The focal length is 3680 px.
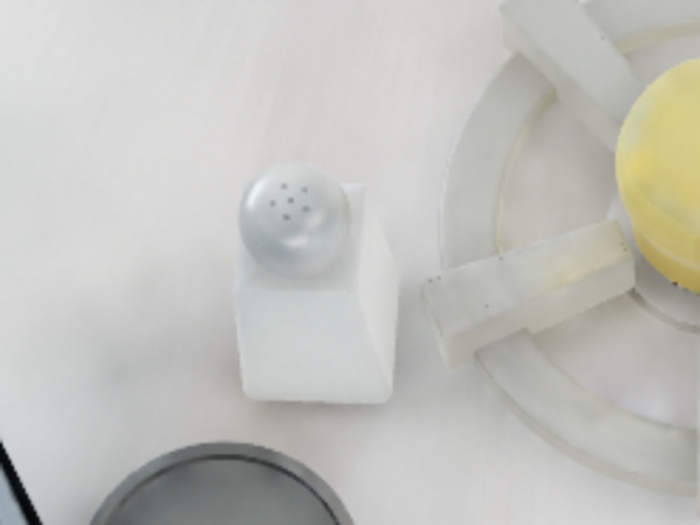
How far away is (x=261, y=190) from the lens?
0.783m

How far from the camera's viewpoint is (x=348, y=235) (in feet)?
2.585

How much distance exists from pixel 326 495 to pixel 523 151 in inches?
4.31

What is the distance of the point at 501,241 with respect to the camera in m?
0.854

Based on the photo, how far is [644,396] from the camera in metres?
0.838

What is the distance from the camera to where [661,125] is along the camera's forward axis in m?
0.809

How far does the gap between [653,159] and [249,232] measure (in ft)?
0.303

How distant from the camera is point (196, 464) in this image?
80.7 centimetres

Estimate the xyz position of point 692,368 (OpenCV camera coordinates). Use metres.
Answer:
(0.078, 0.024, 0.839)

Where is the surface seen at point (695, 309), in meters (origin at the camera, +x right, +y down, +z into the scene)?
(0.079, 0.011, 0.843)

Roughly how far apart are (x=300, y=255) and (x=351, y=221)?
0.052 ft

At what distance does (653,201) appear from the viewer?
80.4 centimetres

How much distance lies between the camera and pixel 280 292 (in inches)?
31.25

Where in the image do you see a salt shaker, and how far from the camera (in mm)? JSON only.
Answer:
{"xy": [283, 320], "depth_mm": 805}
